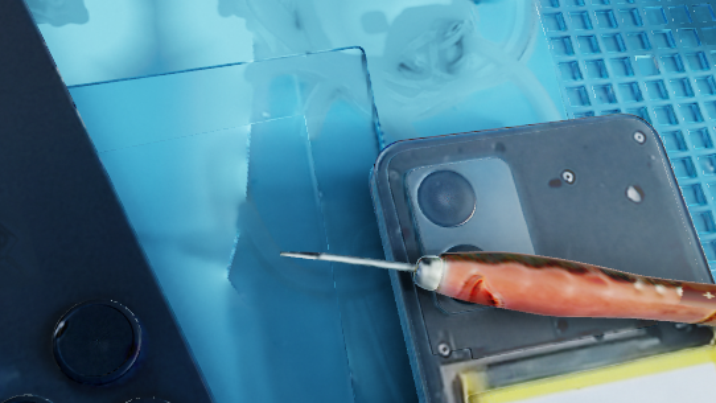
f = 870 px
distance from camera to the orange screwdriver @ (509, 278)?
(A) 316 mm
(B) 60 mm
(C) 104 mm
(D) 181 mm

D

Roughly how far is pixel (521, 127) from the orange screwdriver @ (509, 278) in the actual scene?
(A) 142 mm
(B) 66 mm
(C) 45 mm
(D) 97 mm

C

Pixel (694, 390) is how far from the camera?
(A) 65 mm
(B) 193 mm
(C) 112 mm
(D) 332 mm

B

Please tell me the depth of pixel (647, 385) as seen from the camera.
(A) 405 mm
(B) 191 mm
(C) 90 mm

B

